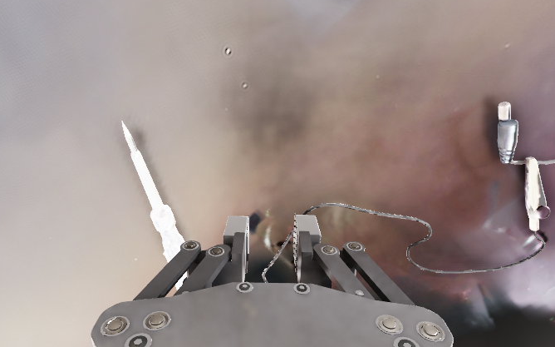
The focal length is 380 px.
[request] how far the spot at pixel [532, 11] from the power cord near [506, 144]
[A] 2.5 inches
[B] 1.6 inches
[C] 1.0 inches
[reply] A
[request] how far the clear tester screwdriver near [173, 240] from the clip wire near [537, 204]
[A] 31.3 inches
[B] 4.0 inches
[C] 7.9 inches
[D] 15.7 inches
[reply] C
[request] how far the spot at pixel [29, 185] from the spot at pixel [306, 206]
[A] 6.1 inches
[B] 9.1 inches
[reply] A
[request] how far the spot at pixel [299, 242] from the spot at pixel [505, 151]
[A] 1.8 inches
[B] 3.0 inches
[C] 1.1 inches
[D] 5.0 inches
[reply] D
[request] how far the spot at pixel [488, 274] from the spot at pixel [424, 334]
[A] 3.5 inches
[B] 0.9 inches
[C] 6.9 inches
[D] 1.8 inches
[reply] C
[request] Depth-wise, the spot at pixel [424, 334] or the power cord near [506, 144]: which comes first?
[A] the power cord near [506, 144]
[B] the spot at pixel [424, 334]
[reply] B
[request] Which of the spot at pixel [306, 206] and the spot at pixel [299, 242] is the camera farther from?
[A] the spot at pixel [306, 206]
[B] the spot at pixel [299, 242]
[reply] A
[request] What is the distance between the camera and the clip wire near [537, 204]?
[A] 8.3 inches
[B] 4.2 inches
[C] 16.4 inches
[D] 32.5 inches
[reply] A
